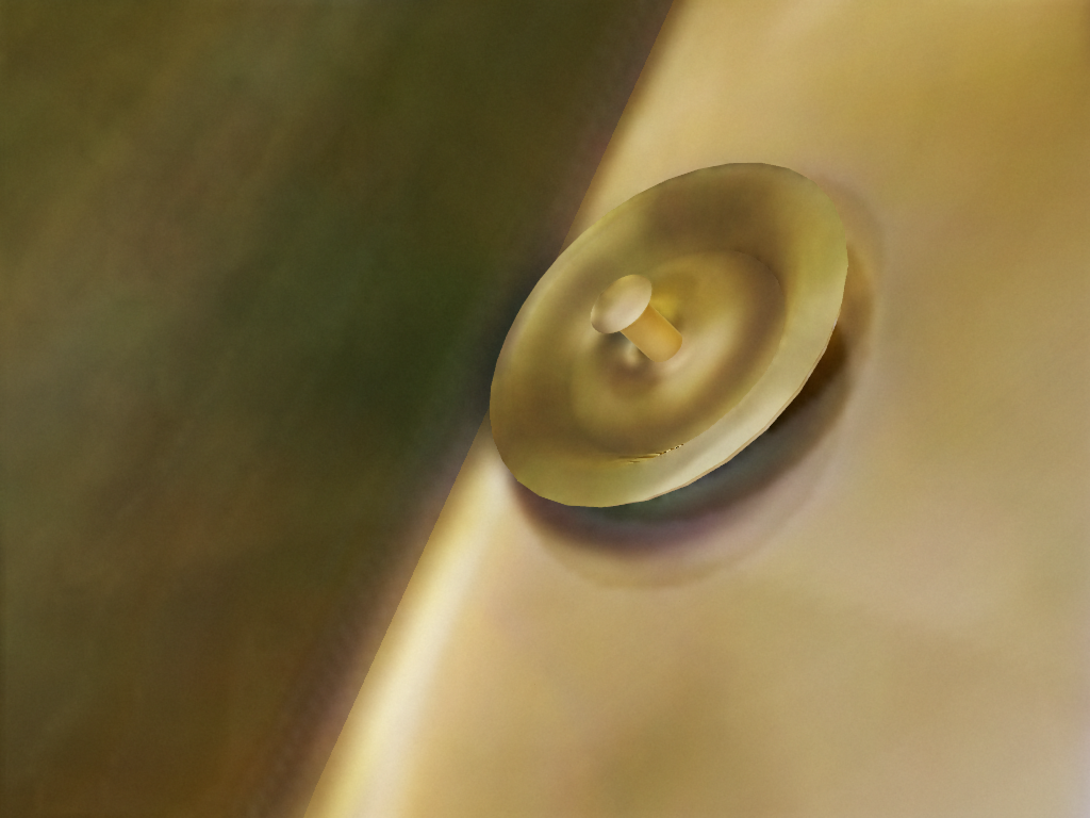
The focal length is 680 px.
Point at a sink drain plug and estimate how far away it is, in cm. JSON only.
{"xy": [579, 369], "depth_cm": 15.3}
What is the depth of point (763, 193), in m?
0.13
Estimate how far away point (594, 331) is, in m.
0.16
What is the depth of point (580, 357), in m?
0.15
